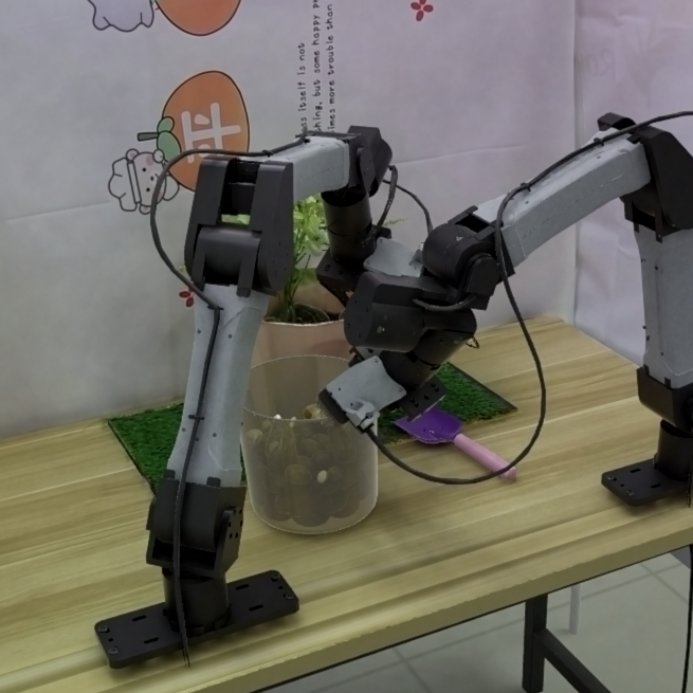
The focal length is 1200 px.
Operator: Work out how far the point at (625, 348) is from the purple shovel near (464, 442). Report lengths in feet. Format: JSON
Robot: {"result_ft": 1.5}
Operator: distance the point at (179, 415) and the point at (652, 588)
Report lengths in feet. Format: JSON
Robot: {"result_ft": 4.1}
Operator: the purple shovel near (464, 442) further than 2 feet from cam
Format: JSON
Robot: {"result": true}
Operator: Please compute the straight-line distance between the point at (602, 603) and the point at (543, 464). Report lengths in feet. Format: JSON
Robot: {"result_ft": 3.4}
